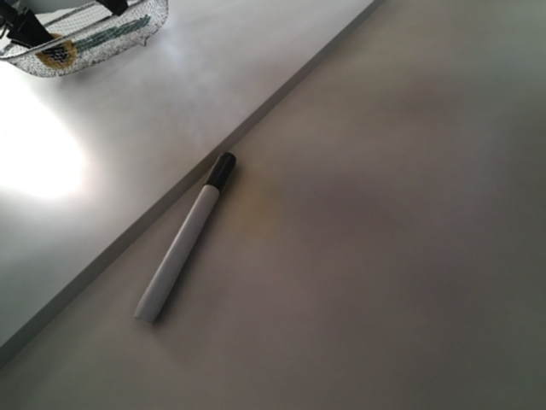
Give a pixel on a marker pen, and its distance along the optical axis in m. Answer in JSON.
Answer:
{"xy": [169, 262], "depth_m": 0.198}

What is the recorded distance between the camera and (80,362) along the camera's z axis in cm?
18.4

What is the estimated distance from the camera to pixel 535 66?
244 mm

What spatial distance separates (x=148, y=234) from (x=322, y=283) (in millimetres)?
145

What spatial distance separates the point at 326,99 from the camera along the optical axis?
29.6 cm

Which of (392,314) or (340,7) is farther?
(340,7)

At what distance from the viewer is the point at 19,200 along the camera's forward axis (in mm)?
309

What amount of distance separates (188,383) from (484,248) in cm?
17.1

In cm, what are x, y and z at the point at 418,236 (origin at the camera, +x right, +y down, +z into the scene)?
(8.4, 1.8, 17.7)

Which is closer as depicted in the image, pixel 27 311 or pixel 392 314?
pixel 392 314

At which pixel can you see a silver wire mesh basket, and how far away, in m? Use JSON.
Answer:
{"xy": [14, 56], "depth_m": 0.467}

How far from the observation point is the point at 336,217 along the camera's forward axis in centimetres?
20.1

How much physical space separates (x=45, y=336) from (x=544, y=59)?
1.398ft

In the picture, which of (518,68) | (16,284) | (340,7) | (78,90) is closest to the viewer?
(16,284)

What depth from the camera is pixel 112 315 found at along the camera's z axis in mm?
200

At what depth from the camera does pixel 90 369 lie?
0.179 m

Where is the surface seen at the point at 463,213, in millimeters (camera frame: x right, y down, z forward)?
(111, 5, 178)

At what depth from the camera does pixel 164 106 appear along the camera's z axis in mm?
359

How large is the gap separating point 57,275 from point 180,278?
0.313 feet
